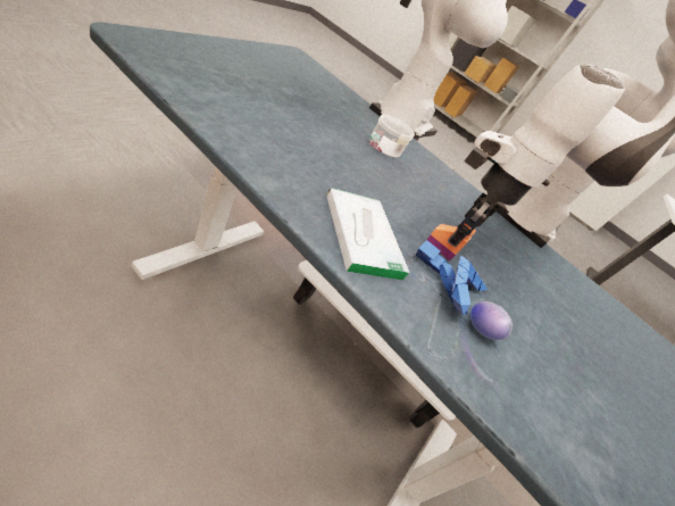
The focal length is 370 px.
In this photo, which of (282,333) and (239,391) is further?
(282,333)

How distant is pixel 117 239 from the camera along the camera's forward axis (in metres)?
1.325

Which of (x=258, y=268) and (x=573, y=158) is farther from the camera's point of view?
(x=258, y=268)

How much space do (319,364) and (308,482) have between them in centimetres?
37.8

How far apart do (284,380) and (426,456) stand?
53.7 cm

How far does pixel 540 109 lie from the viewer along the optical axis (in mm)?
565

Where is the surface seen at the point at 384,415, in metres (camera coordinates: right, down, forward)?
(0.166, 0.575, 1.309)

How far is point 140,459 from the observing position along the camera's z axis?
921mm

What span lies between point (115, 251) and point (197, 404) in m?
0.625

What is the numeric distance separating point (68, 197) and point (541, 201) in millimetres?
1595

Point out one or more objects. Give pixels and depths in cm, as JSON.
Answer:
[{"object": "purple egg", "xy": [486, 320], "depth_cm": 59.9}, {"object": "orange block", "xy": [447, 230], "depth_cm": 73.4}, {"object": "blue snake puzzle", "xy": [457, 288], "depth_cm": 58.9}, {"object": "clear plastic jar", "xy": [386, 140], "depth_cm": 96.0}]

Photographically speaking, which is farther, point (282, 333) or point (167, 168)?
point (167, 168)

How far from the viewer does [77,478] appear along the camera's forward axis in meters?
0.847

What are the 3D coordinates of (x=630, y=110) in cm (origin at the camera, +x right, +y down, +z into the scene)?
(63.7, -31.0, 80.7)

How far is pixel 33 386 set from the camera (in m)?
0.926

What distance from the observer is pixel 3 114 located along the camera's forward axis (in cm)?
149.6

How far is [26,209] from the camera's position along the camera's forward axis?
1248 millimetres

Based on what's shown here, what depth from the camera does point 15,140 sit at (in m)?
1.429
